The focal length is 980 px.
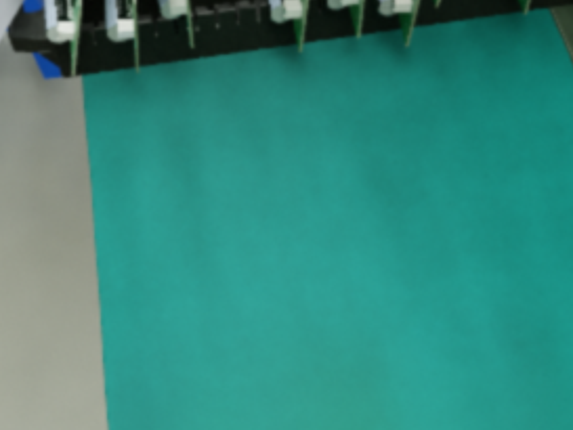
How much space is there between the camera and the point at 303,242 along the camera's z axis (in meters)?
0.553

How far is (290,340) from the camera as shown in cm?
51.9

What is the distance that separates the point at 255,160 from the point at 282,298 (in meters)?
0.095

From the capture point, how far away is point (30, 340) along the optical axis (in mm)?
1294

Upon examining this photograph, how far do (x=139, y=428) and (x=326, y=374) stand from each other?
0.100 metres

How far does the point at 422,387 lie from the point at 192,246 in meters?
0.149

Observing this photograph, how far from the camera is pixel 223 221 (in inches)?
22.11

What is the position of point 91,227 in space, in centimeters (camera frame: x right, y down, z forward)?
(-28.1, 1.8, 139.5)

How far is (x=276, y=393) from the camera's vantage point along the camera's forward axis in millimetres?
503

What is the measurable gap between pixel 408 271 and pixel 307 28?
0.588 ft

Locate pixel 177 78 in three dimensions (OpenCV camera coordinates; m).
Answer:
(-0.070, -0.087, 0.622)

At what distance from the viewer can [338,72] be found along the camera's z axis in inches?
24.53

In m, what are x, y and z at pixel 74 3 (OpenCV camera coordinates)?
(-0.123, -0.123, 0.563)

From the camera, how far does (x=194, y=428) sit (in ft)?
1.614

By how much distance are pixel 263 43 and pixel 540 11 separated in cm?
17.9

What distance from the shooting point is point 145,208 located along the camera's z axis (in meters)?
0.567

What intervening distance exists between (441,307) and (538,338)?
0.051m

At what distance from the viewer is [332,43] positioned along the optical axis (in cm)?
63.7
